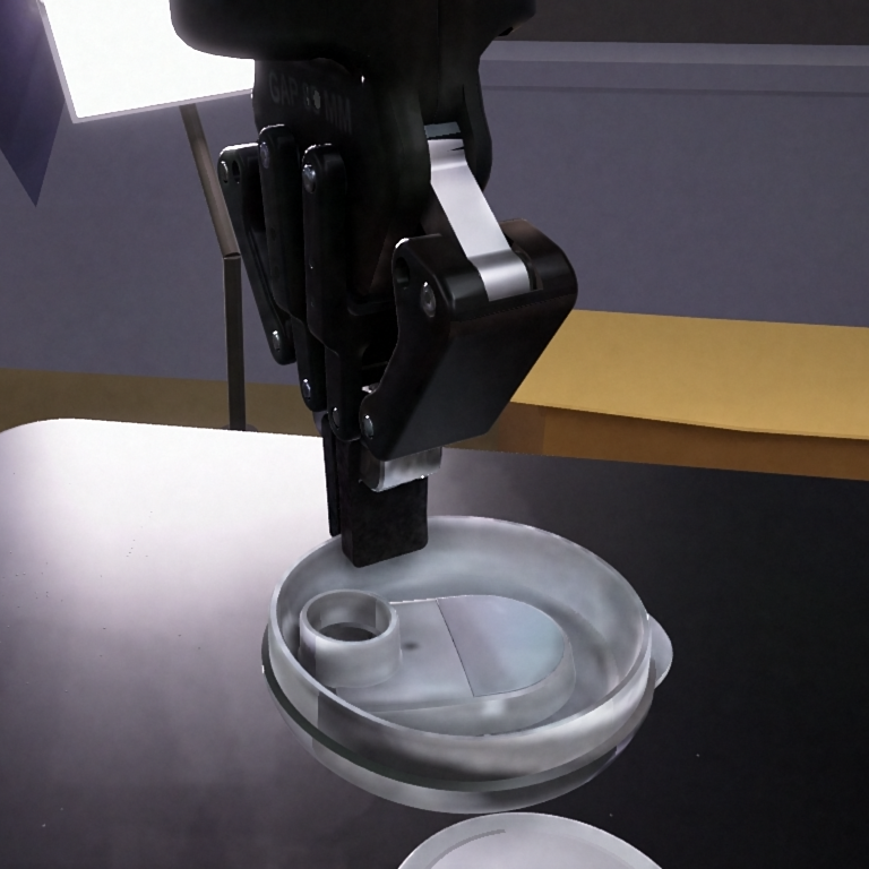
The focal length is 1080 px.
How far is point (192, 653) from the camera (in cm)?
52.2
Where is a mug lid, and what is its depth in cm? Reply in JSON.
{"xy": [536, 706], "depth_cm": 23.8}
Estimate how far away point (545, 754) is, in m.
0.21
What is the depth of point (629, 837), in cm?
41.9
